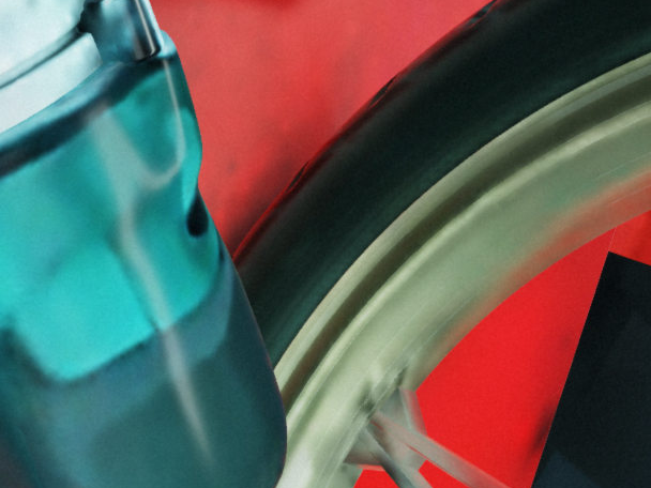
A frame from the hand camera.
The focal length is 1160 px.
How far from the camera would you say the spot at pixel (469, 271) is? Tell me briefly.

It's 17.0 in away.

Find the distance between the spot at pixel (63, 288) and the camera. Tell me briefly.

About 6.8 in from the camera.

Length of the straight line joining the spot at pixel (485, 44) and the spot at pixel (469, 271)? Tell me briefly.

3.2 in or so.

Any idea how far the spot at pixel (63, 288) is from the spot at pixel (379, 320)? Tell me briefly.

About 10.8 in apart.

